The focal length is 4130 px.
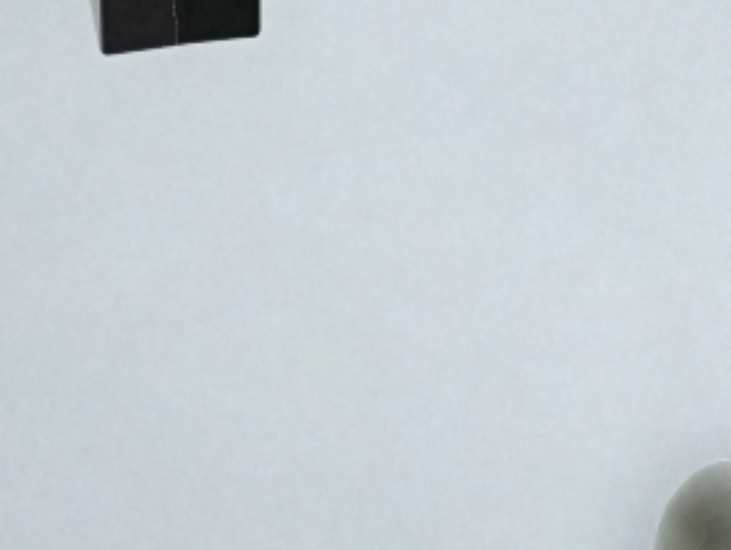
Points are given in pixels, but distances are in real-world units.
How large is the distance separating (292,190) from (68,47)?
3.0cm

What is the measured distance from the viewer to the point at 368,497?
424 mm

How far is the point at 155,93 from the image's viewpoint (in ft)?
1.46

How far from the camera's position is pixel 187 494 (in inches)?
16.67

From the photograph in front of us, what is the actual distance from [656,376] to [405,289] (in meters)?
0.03

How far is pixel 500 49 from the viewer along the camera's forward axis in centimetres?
44.9

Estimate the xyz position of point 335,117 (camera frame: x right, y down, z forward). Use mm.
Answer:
(-3, -17, 444)

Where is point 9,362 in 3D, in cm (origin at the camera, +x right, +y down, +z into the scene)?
(-3.7, 0.9, 42.9)

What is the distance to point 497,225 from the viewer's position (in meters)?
0.44

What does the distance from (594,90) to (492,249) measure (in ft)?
0.07

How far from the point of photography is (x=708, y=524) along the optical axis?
38.9cm

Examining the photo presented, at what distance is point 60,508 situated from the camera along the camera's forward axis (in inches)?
16.62

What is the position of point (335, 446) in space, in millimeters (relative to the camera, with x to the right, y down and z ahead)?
(-3, 18, 427)

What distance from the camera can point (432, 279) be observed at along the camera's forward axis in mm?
436

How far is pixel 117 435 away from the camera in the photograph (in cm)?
42.6
